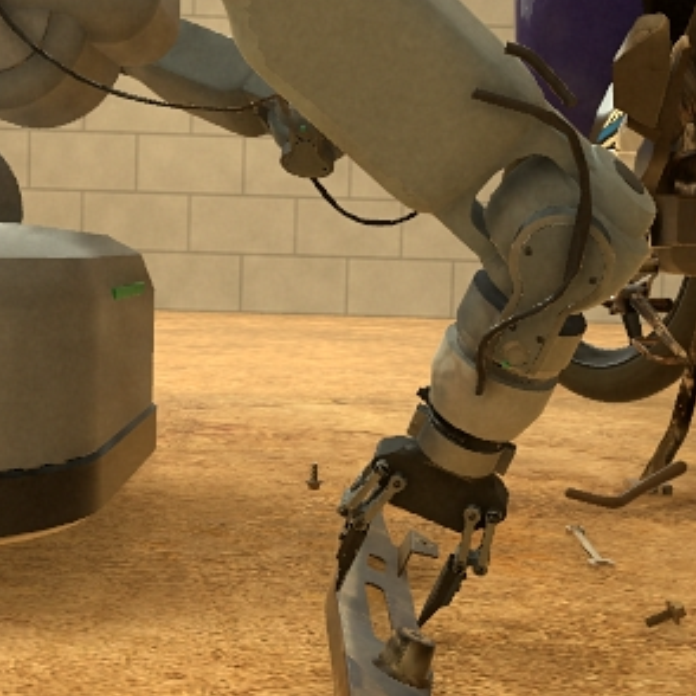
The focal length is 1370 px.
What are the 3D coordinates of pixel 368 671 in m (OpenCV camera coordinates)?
(0.012, 0.186, 0.794)

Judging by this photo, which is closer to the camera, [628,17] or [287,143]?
[287,143]

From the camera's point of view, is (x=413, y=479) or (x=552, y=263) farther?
(x=413, y=479)

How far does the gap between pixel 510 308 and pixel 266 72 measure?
0.188m

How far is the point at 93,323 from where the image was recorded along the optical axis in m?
1.025

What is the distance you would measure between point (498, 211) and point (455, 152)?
0.052m

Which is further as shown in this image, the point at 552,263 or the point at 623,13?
the point at 623,13

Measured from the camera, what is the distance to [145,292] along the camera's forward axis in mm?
1272

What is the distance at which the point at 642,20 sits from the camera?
112.6 centimetres

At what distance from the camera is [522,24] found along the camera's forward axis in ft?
6.139

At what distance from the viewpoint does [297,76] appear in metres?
0.737

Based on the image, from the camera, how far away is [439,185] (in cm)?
76.2

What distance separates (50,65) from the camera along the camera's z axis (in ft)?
3.519

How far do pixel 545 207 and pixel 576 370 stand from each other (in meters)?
1.616

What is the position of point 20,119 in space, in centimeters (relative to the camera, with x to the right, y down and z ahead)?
(-27.7, -19.3, 116.4)

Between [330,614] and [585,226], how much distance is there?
33.3 cm

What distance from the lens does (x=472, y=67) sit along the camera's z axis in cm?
72.6
